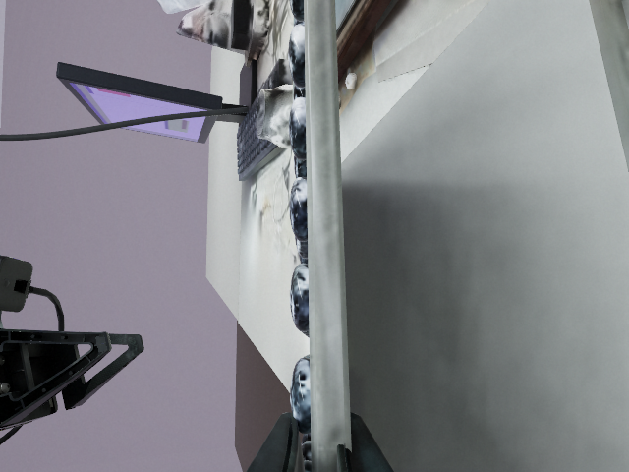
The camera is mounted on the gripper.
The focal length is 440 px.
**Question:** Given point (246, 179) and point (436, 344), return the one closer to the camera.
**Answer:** point (436, 344)

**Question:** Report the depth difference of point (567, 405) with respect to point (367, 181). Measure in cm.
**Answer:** -12.3 centimeters

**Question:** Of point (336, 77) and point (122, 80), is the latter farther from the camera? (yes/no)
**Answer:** yes

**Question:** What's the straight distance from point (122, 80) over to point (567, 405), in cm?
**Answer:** 78.3 centimeters

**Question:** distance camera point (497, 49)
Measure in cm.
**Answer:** 14.2 centimeters

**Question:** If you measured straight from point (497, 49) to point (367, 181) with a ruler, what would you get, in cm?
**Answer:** 10.4 centimeters

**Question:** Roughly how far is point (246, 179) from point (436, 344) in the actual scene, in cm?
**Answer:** 90.8 centimeters

